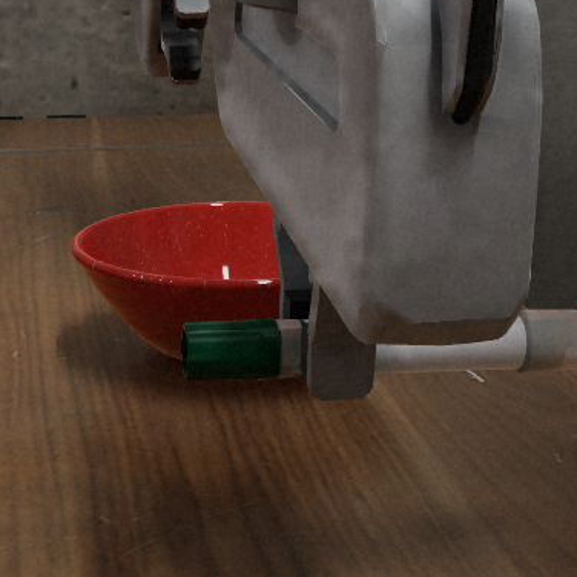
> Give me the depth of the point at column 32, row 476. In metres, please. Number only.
0.451
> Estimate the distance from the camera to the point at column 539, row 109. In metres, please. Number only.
0.234
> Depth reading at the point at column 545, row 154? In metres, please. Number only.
1.500
